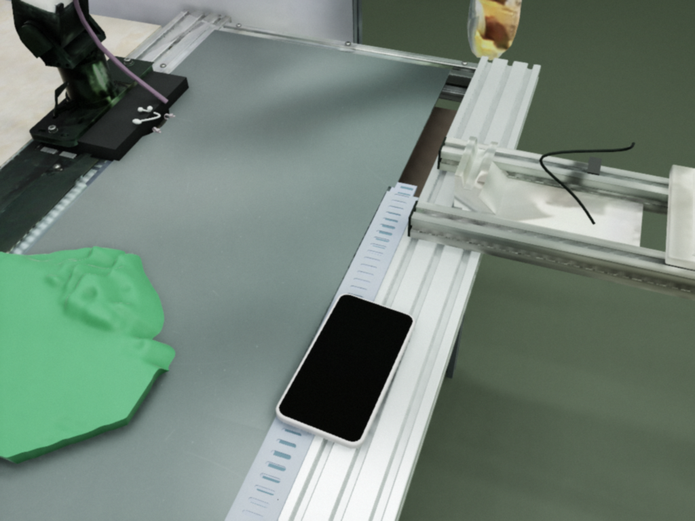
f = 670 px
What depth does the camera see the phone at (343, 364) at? 622 millimeters
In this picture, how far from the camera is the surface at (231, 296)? 696 millimeters
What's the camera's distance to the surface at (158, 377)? 629 millimeters
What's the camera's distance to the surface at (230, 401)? 610 millimeters
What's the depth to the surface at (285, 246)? 745 millimeters
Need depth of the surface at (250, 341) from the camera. 656 millimeters
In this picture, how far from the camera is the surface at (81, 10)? 847 millimeters
